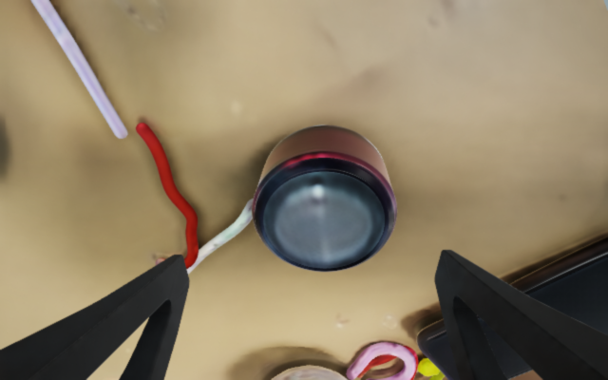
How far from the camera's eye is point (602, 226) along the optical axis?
193 mm

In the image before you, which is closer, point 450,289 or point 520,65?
point 450,289

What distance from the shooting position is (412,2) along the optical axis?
0.141 meters

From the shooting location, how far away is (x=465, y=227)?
19.8 centimetres

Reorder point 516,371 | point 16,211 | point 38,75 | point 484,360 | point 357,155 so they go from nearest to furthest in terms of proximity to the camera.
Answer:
point 484,360 → point 357,155 → point 38,75 → point 16,211 → point 516,371

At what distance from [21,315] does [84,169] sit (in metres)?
0.166

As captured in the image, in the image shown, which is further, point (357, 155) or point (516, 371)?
point (516, 371)

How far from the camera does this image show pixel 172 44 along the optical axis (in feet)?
0.507

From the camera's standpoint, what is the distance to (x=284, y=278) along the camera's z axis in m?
0.228

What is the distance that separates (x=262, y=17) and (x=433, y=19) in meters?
0.076

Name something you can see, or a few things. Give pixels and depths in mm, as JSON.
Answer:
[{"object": "whitish pipe cleaner", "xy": [239, 225], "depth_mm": 191}, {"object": "long lavender pipe cleaner", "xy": [110, 114], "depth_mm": 169}, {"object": "red bent pipe cleaner", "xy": [189, 213], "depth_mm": 195}]

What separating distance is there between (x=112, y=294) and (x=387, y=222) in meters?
0.110

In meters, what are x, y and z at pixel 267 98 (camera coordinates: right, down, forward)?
(-0.018, -0.046, 0.165)

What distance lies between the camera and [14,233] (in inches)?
8.62

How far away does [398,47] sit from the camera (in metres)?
0.151

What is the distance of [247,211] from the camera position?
183mm

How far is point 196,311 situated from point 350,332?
119 mm

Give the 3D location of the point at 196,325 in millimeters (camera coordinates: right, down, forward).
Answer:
(-85, 107, 258)
